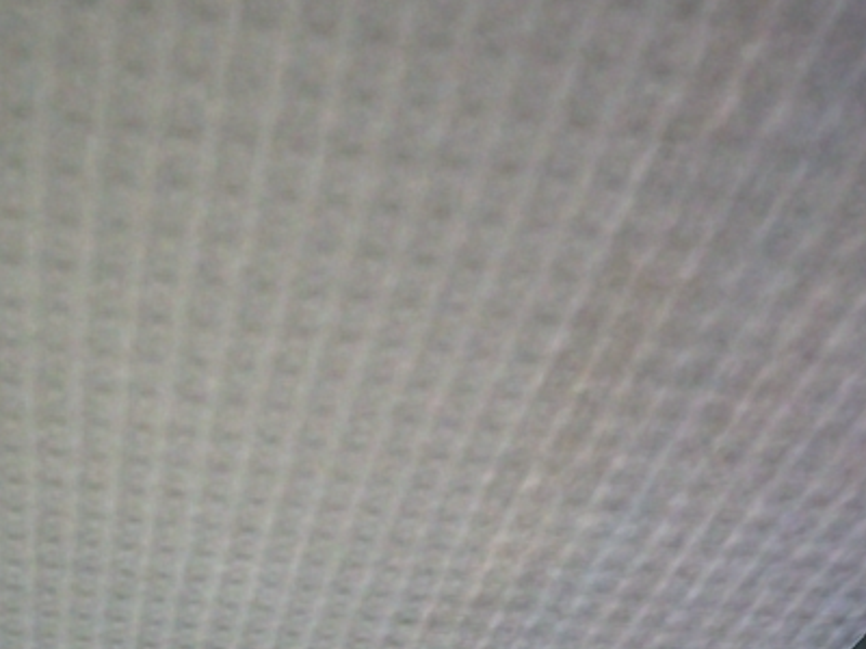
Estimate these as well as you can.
The distance from the gripper fingertips to point 860,440 is what? Use mm. It's 198mm.
Tell me the along-axis distance from the gripper's tips to point 544,68. Use mm. Looks like 107mm.
Should the TCP slide left or right to align with point 544,68? Right for point 544,68.
